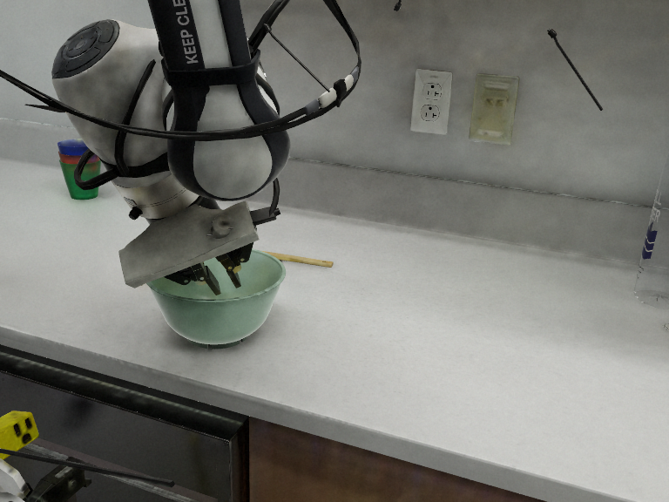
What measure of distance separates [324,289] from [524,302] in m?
0.293

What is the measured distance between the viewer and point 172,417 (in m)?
0.722

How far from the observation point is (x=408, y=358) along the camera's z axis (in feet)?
2.462

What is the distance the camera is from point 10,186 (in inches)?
52.20

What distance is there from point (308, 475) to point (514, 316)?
363 mm

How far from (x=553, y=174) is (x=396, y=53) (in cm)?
35.0

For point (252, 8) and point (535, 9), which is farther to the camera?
point (252, 8)

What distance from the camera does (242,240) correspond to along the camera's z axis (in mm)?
600

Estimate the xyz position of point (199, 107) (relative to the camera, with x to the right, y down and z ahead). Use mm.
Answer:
(-100, -106, 461)

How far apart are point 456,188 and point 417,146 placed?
106 mm

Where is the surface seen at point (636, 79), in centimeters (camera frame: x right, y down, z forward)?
(48.1, -27.3, 99.4)

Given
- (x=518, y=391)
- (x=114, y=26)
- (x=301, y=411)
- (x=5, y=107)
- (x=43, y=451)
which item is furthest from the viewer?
(x=5, y=107)

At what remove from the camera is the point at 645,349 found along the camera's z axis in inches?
31.48

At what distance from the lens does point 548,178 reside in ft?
3.585

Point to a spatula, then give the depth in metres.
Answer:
(289, 258), 1.009 metres

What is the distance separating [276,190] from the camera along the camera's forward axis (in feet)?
2.005

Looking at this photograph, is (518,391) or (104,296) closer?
(518,391)

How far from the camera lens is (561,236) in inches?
43.56
